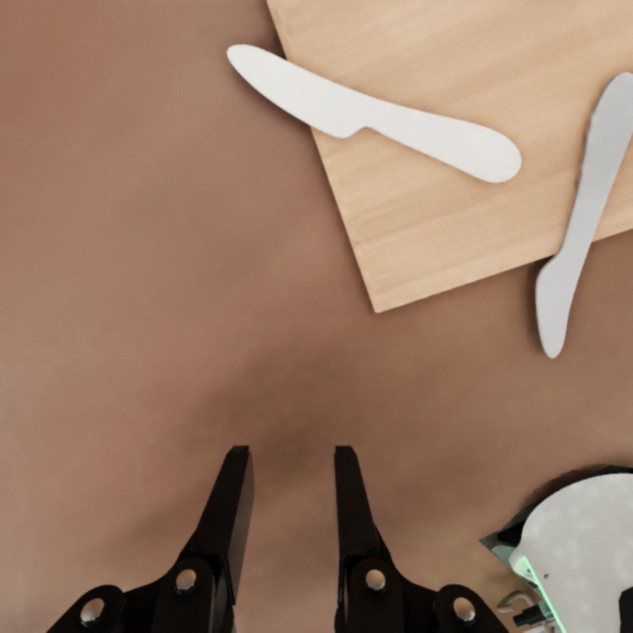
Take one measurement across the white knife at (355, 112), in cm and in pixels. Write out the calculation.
Actual size ≈ 17.1 cm
Edges: (238, 72), (519, 170)
Size in the image = √((519 - 238)² + (170 - 72)²) = 298 px
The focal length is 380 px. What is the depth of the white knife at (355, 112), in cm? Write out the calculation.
Distance = focal length × actual size / size in the image = 380 × 17.1 / 298 = 21.8 cm
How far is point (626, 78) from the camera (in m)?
0.20
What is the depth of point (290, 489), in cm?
37.6
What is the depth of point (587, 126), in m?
0.22
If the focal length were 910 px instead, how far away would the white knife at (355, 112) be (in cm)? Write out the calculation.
Distance = focal length × actual size / size in the image = 910 × 17.1 / 298 = 52.2 cm
